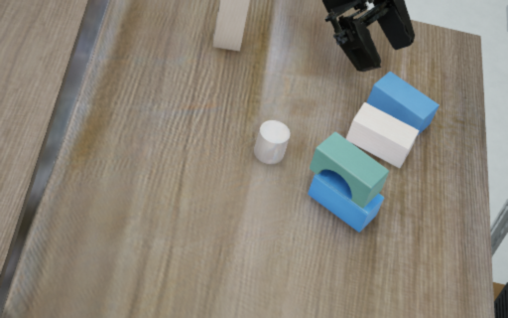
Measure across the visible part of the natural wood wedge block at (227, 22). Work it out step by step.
Physical span ≈ 2.9 cm
Edges: (216, 20), (244, 26)
Apparent span = √((244 − 216)² + (26 − 20)²) = 29 px
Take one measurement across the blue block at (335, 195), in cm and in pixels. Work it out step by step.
Physical span ≈ 6.8 cm
Edges: (310, 183), (376, 216)
Apparent span = √((376 − 310)² + (216 − 183)²) = 74 px
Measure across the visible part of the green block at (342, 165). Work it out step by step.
Physical span ≈ 7.1 cm
Edges: (317, 146), (379, 192)
Apparent span = √((379 − 317)² + (192 − 146)²) = 77 px
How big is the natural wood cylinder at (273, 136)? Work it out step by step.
Physical span ≈ 4.0 cm
Edges: (265, 162), (278, 121)
Apparent span = √((278 − 265)² + (162 − 121)²) = 43 px
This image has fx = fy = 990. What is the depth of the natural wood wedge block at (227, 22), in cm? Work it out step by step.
Depth = focal length × physical span ÷ apparent span = 990 × 2.9 ÷ 29 = 99.0 cm
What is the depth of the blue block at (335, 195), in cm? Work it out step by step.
Depth = focal length × physical span ÷ apparent span = 990 × 6.8 ÷ 74 = 91.0 cm
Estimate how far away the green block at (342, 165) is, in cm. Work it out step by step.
Depth = focal length × physical span ÷ apparent span = 990 × 7.1 ÷ 77 = 91.3 cm
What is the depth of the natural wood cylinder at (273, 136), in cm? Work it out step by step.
Depth = focal length × physical span ÷ apparent span = 990 × 4.0 ÷ 43 = 92.1 cm
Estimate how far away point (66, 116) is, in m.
0.91
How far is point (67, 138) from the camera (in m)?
0.91
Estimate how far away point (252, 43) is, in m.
1.04
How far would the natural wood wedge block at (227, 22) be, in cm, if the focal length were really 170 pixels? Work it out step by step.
Depth = focal length × physical span ÷ apparent span = 170 × 2.9 ÷ 29 = 17.0 cm
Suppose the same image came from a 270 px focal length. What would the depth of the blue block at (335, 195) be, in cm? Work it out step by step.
Depth = focal length × physical span ÷ apparent span = 270 × 6.8 ÷ 74 = 24.8 cm
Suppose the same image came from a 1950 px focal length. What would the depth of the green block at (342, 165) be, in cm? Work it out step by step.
Depth = focal length × physical span ÷ apparent span = 1950 × 7.1 ÷ 77 = 179.8 cm
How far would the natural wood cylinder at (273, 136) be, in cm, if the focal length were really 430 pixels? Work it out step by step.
Depth = focal length × physical span ÷ apparent span = 430 × 4.0 ÷ 43 = 40.0 cm
